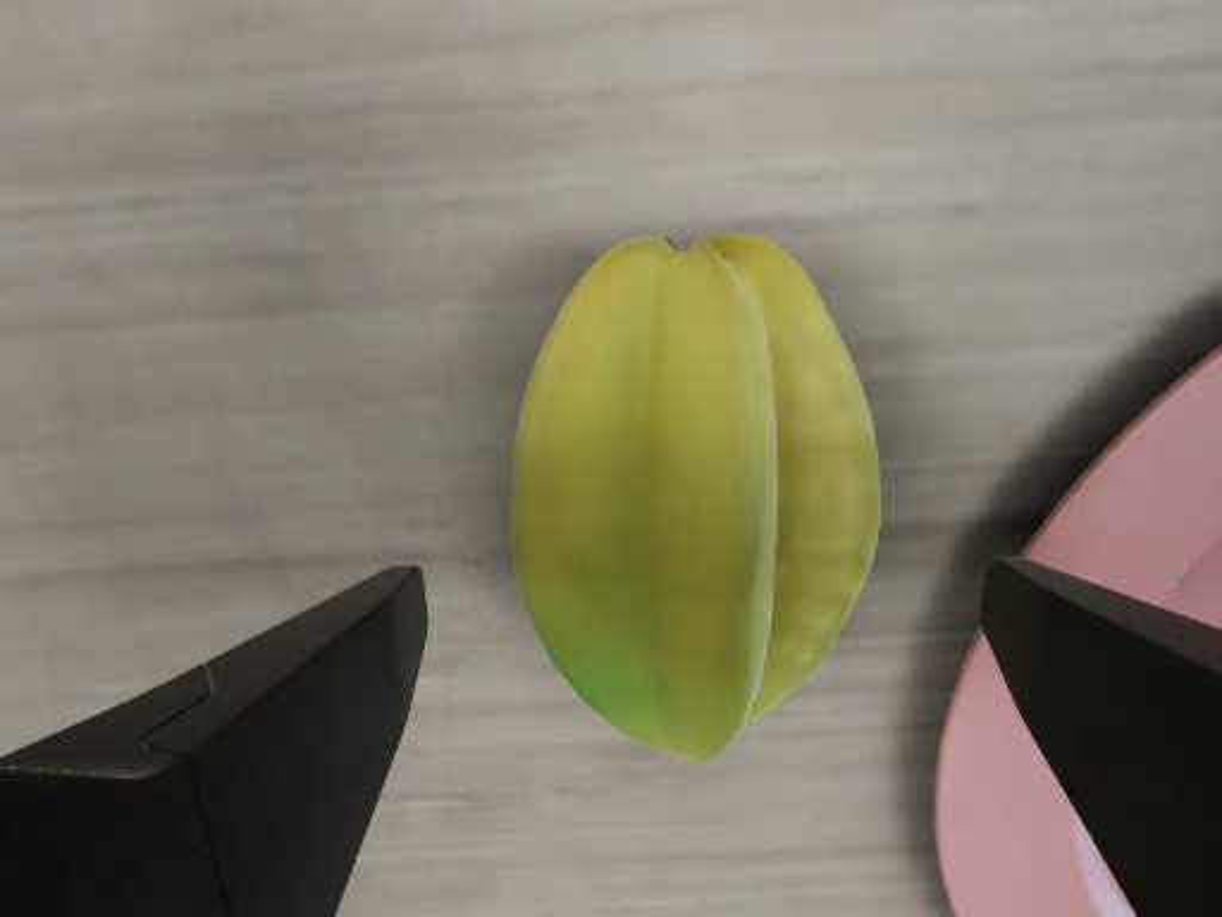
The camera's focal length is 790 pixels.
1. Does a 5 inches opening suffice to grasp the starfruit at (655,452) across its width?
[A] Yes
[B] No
A
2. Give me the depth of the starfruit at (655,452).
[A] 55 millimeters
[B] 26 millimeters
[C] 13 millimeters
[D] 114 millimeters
D
